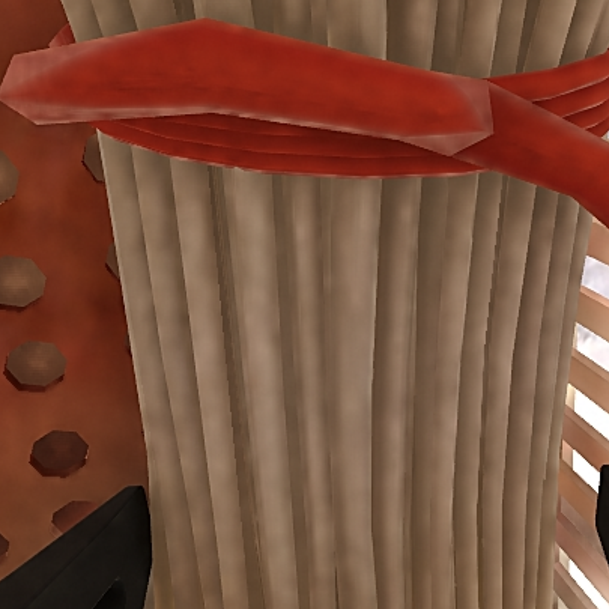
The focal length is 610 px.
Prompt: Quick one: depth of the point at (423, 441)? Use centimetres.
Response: That's 8 cm.

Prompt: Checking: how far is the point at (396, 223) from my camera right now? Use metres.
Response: It's 0.06 m away.

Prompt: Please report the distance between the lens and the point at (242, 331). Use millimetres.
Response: I'd estimate 72 mm.

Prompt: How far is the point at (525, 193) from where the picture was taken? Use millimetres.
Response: Its depth is about 66 mm.

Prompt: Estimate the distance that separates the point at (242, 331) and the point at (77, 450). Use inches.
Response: That's roughly 4 in.

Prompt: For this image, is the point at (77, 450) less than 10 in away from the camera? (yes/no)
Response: yes

